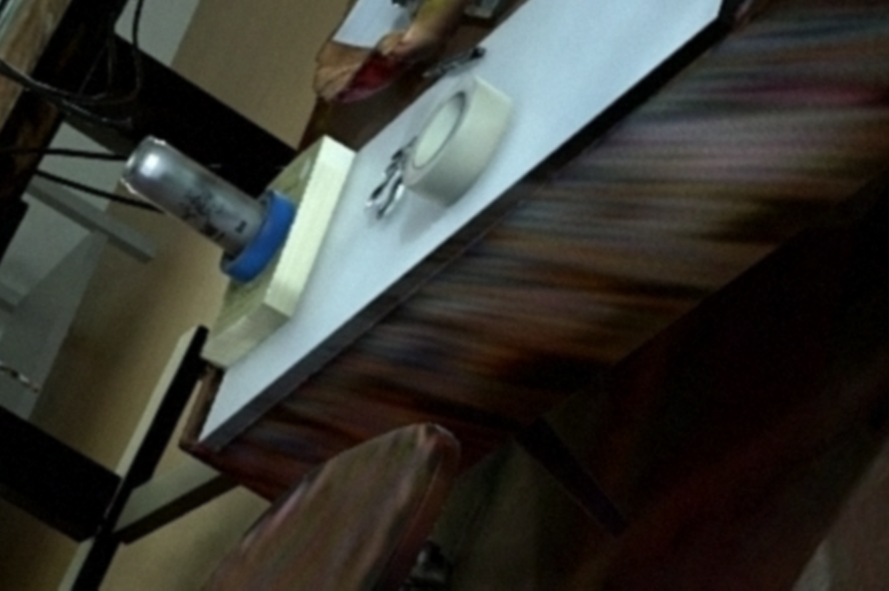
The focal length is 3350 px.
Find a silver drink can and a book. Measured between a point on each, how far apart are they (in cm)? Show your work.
Silver drink can: at (141, 171), depth: about 316.9 cm
Book: at (310, 193), depth: about 322.8 cm
Difference across the image: about 15.8 cm
Depth difference = 322.8 - 316.9 = 5.9 cm
Distance = sqrt(difference across the image^2 + depth difference^2) = sqrt(15.8^2 + 5.9^2) = 16.9 cm
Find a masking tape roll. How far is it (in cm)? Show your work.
Location: (455, 151)
Edge pixels: (421, 196), (493, 88)
Apparent size = sqrt((493 - 421)^2 + (196 - 88)^2) = 130 px
Actual size: about 11.2 cm
Distance = focal length * actual size / apparent size = 3350 * 11.2 / 130 = 288.6 cm
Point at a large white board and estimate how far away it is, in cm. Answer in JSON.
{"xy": [672, 7], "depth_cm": 266.8}
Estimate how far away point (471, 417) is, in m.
3.037
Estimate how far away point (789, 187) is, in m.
2.681
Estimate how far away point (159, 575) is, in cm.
469.6
